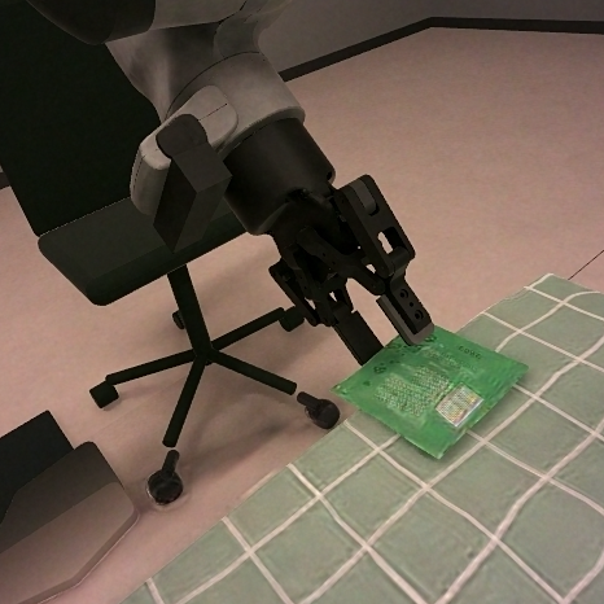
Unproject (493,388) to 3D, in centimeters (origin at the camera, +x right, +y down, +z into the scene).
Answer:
(12.1, 5.5, 34.1)

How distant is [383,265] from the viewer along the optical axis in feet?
1.030

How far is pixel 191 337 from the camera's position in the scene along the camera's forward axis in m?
1.334

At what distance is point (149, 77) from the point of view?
35.4cm

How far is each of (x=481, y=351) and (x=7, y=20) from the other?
3.605 ft

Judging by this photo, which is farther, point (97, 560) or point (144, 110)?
point (144, 110)

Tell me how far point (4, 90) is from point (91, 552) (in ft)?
3.059

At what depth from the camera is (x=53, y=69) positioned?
109.5 centimetres

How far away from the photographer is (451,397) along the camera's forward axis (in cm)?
33.9

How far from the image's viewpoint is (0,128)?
107.4 cm

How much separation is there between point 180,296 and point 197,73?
3.128 ft

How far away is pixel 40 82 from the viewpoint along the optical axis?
1.088 m

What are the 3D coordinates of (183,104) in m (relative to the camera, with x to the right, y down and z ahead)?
(-0.076, -0.126, 0.341)

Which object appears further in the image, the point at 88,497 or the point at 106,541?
the point at 88,497

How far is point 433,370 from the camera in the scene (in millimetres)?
359

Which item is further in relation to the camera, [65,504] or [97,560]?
[65,504]

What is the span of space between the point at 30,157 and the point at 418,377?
1.073 meters
